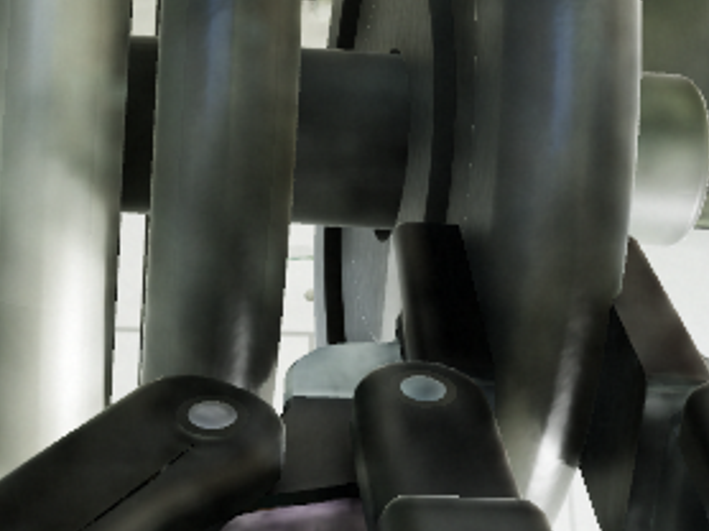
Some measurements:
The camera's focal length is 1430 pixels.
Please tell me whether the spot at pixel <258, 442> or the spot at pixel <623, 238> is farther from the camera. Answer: The spot at pixel <623, 238>.
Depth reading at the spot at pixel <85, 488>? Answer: 10.7 cm.
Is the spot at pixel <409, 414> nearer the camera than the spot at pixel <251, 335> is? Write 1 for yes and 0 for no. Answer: 1
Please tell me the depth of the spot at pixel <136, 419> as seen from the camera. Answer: 11.6 cm.
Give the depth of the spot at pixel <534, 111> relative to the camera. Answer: 14.4 cm.
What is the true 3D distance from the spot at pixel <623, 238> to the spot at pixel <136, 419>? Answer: 5.7 cm.
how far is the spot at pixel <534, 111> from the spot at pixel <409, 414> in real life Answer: 3.9 cm.
